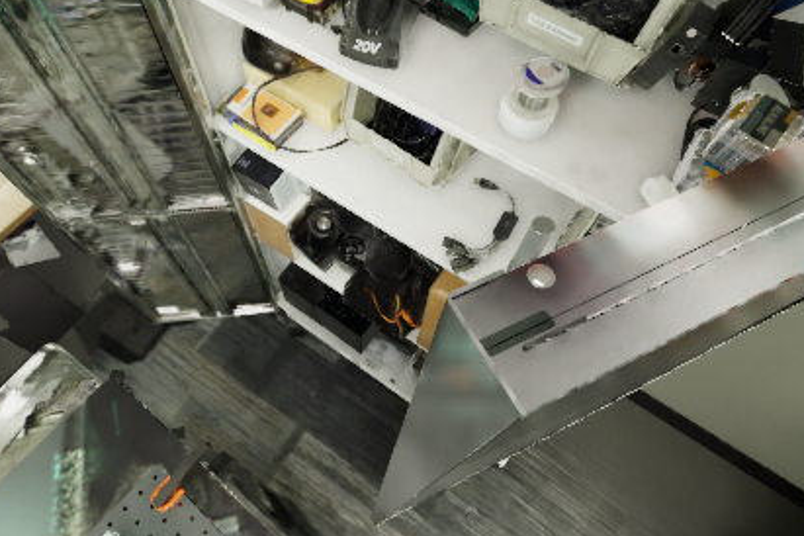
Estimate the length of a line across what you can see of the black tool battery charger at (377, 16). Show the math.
Real span ≈ 8.5 cm
Endpoints: (348, 7), (412, 28)
Apparent span = √((412 − 348)² + (28 − 7)²) = 67 px
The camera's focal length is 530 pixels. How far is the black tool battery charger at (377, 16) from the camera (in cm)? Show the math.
Distance = focal length × real span ÷ apparent span = 530 × 8.5 ÷ 67 = 67.2 cm
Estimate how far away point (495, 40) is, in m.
0.691
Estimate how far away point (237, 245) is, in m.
1.416
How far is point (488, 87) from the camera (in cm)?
65.6
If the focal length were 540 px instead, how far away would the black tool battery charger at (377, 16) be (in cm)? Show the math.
Distance = focal length × real span ÷ apparent span = 540 × 8.5 ÷ 67 = 68.5 cm
